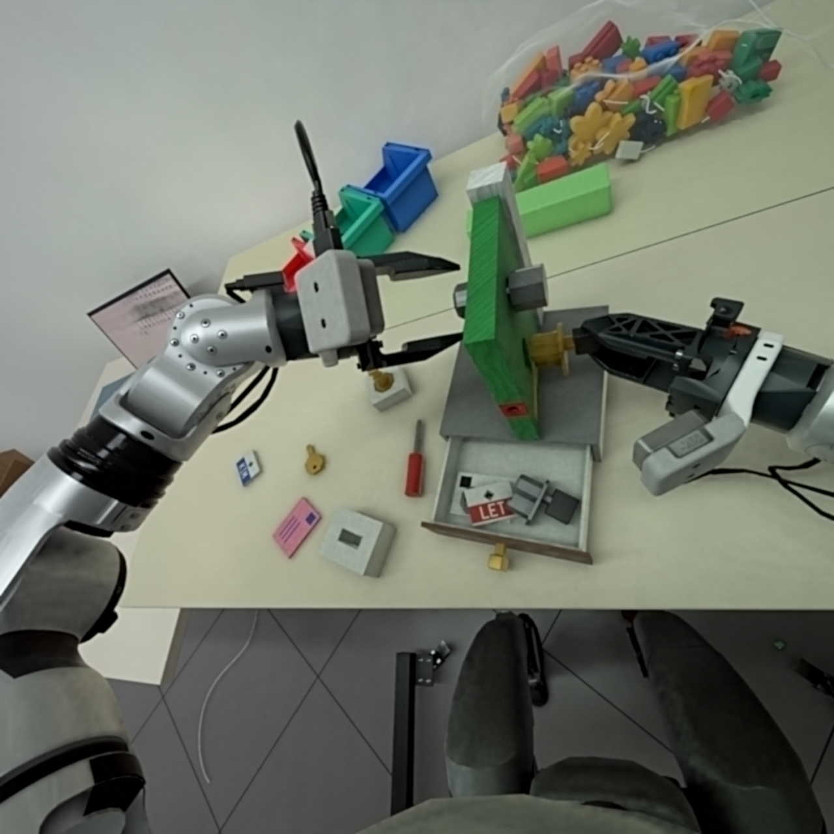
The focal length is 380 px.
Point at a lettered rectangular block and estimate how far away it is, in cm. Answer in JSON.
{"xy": [484, 511], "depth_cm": 37.7}
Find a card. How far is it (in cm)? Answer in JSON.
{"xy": [290, 543], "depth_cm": 49.1}
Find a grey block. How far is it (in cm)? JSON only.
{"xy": [364, 548], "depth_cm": 40.9}
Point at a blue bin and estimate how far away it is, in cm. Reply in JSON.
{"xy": [416, 190], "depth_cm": 64.7}
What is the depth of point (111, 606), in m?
0.239
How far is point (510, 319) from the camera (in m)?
0.280
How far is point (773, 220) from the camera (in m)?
0.407
